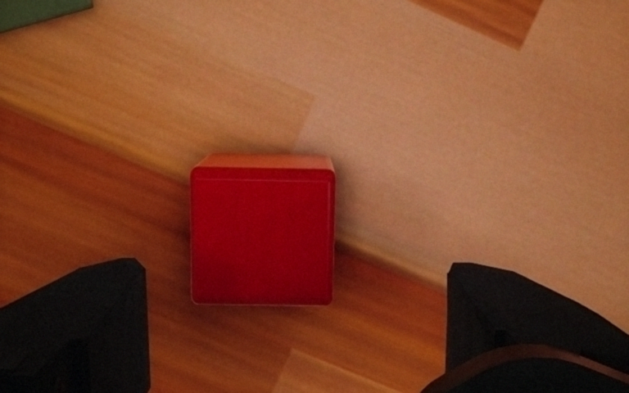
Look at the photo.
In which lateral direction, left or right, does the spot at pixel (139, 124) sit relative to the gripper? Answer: left
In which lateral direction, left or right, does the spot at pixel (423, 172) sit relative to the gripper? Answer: right
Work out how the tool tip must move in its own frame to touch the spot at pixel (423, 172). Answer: right: 3.0 cm, up: 2.0 cm, forward: 5.1 cm
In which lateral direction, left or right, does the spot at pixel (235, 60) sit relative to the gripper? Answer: left
